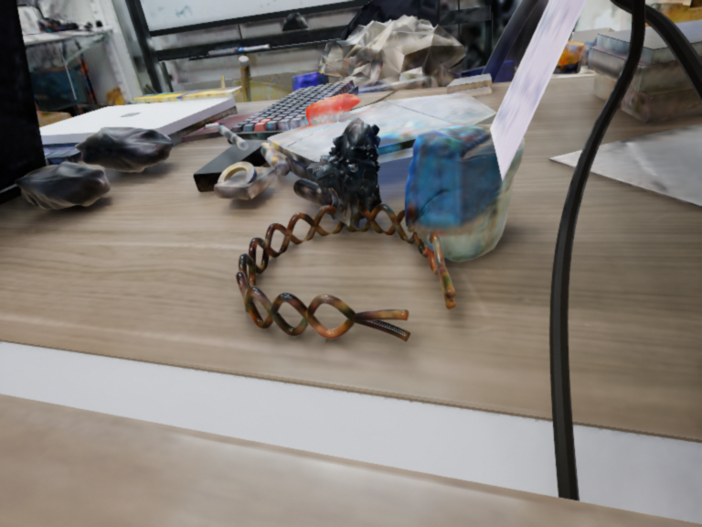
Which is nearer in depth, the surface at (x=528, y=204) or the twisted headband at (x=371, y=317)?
Should be the twisted headband at (x=371, y=317).
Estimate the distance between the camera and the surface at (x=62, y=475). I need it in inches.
4.7 in or so.
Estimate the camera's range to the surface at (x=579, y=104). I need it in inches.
The surface at (x=579, y=104) sits about 23.3 in away.
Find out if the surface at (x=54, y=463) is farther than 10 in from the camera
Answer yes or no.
No.
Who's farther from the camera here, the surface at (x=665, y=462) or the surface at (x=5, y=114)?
Looks like the surface at (x=5, y=114).
